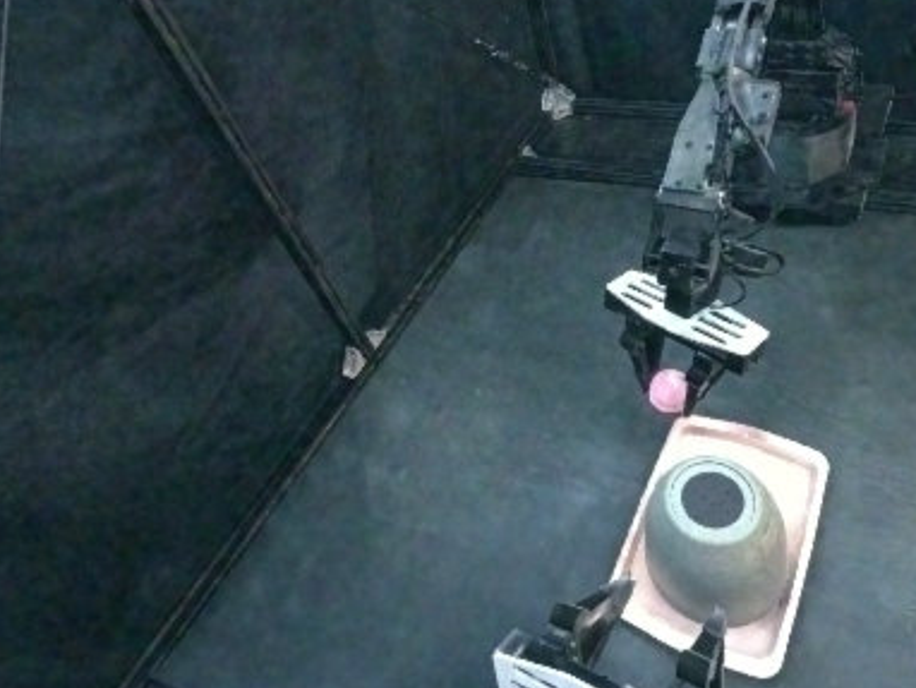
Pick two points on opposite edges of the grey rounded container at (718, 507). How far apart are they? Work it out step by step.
Real size ≈ 10.9 cm
Edge pixels: (645, 541), (785, 541)
Size in the image = 785 − 645 = 140 px
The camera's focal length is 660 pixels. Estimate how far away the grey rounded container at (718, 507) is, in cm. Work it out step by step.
Depth = focal length × real size / size in the image = 660 × 10.9 / 140 = 51.4 cm
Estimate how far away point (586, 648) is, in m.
0.470
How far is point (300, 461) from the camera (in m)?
0.781
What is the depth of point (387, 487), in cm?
74.2
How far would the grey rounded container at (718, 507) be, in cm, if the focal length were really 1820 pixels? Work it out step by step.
Depth = focal length × real size / size in the image = 1820 × 10.9 / 140 = 141.7 cm
